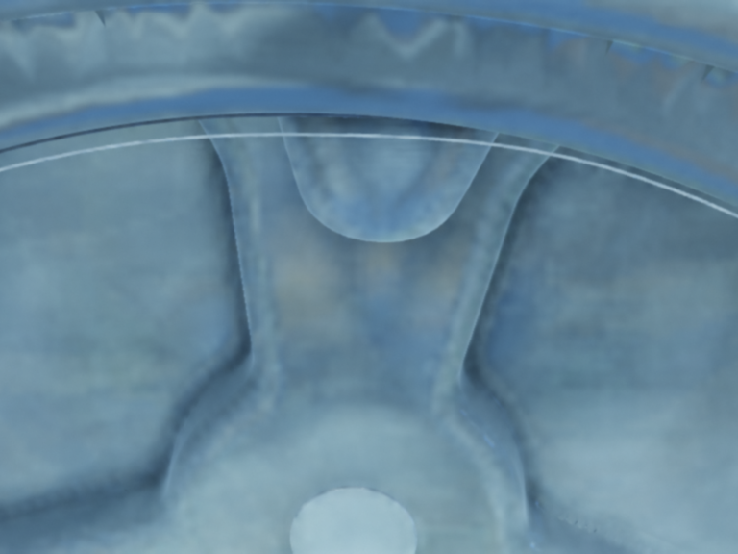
What depth would a depth sensor at the camera report for the spot at (204, 72)?
Options: 10.3 centimeters | 57.2 centimeters | 18.2 centimeters | 32.3 centimeters
10.3 centimeters
What depth would a depth sensor at the camera report for the spot at (559, 372)?
Options: 6.9 centimeters | 3.8 centimeters | 12.5 centimeters | 22.6 centimeters
22.6 centimeters
What depth would a depth sensor at the camera report for the spot at (469, 505)?
Options: 229.8 centimeters | 48.0 centimeters | 105.1 centimeters | 22.0 centimeters
22.0 centimeters
What depth would a depth sensor at the camera report for the spot at (387, 494)?
Options: 78.9 centimeters | 51.4 centimeters | 33.5 centimeters | 21.8 centimeters
21.8 centimeters
What depth would a depth sensor at the camera report for the spot at (674, 109)?
Options: 10.3 centimeters | 6.5 centimeters
10.3 centimeters
What depth would a depth sensor at the camera report for the spot at (335, 9)?
Options: 20.5 centimeters | 9.8 centimeters
9.8 centimeters
